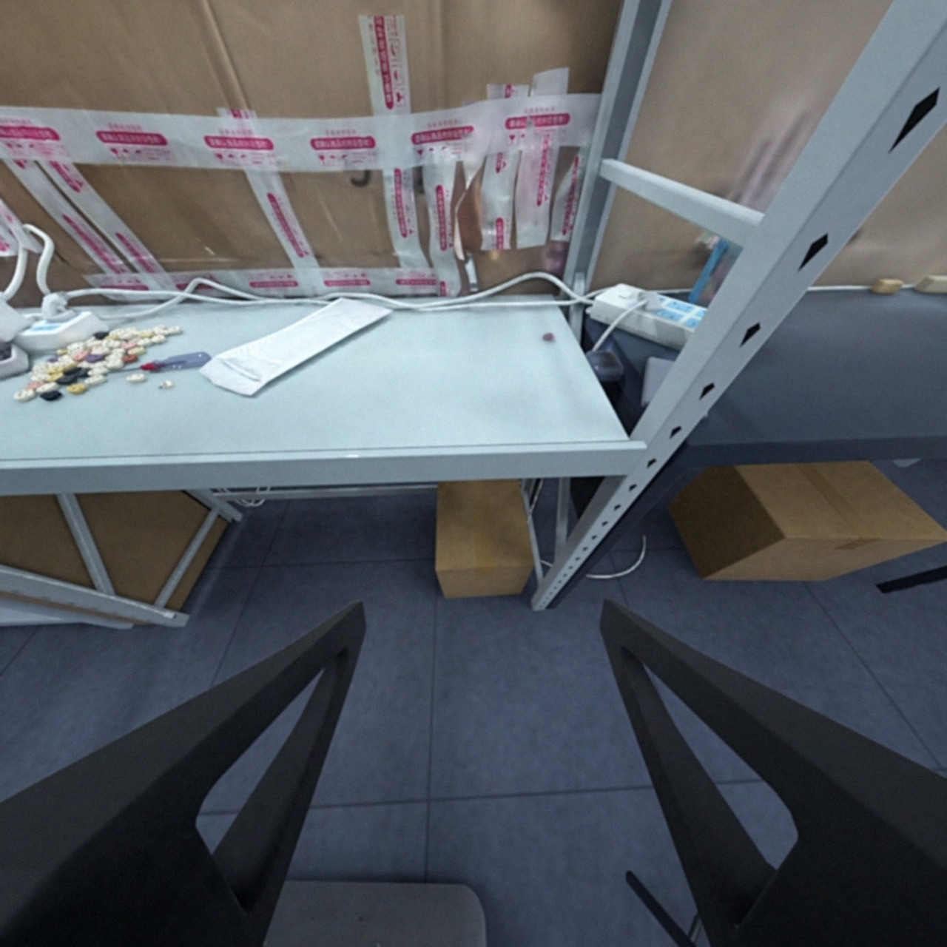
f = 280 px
tool-frame planar TCP move to pixel column 769, row 277: Right by 0.186 m, up by 0.146 m.
pixel column 792, row 231 horizontal side vs hand: Right.
pixel column 308, row 371 in-plane end effector correction: Left by 0.242 m, up by 0.094 m.
fingers to pixel column 308, row 371 forward along the gripper's pointing direction: 0.334 m.
TCP approach distance pixel column 769, row 277: 0.131 m.
